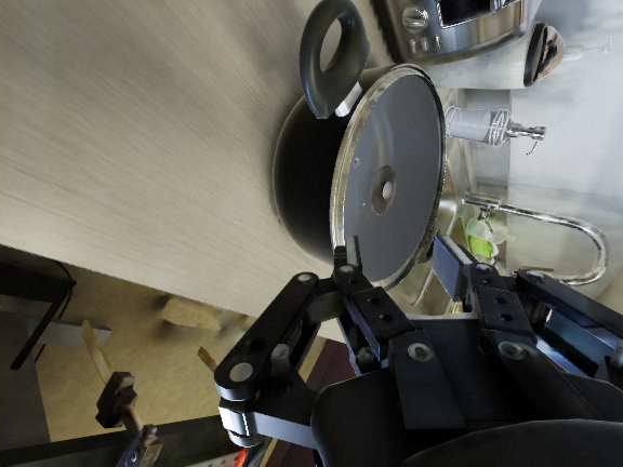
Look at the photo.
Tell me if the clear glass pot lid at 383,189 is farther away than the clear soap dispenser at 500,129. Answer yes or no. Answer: No.
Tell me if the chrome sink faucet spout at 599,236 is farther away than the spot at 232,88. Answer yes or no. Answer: Yes.
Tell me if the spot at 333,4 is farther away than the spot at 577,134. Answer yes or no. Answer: No.
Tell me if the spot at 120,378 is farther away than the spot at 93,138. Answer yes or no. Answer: Yes.
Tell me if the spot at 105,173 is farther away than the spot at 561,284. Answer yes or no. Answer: Yes.
